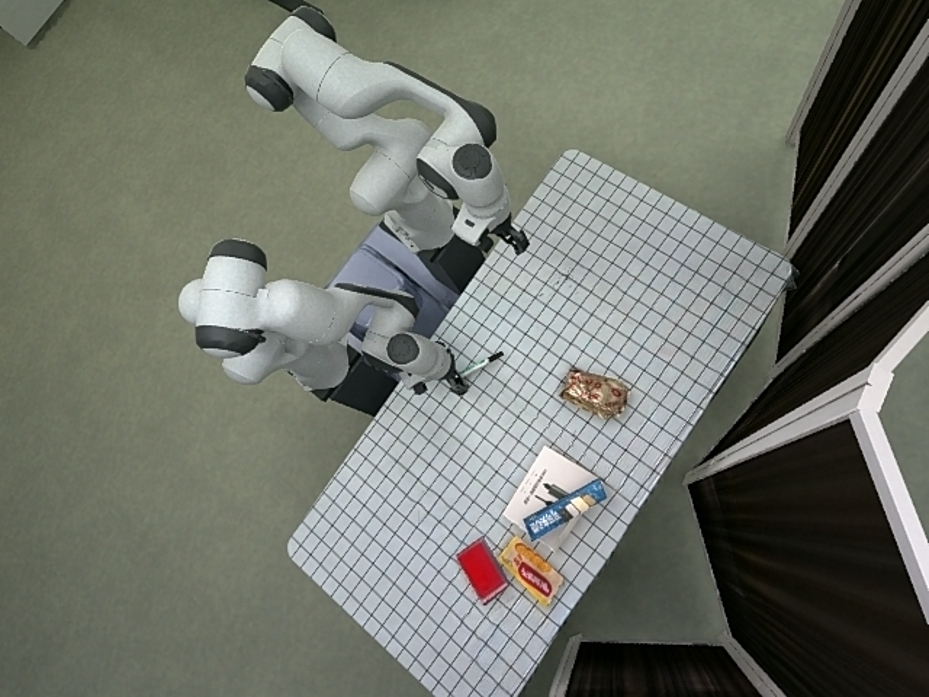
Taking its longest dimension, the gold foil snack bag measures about 0.16 meters.
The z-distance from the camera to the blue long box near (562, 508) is 1.45 meters.
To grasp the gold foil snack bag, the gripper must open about 0.10 meters.
